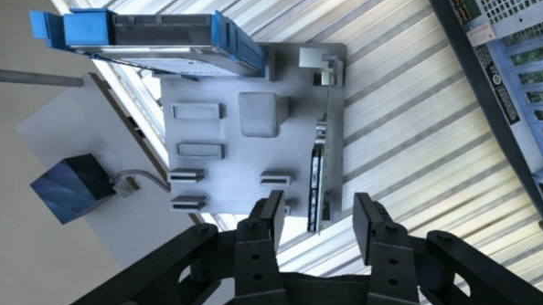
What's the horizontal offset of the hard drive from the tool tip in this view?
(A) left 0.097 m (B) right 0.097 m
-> A
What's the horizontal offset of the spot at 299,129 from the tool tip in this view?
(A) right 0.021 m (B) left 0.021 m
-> B
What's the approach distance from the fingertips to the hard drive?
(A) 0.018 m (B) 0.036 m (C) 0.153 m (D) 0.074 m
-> B
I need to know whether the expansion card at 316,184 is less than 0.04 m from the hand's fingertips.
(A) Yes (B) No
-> B
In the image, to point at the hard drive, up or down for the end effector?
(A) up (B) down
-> A
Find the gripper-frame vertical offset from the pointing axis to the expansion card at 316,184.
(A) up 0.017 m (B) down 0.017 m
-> B
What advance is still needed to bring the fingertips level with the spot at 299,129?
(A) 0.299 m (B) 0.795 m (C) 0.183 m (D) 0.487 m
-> C
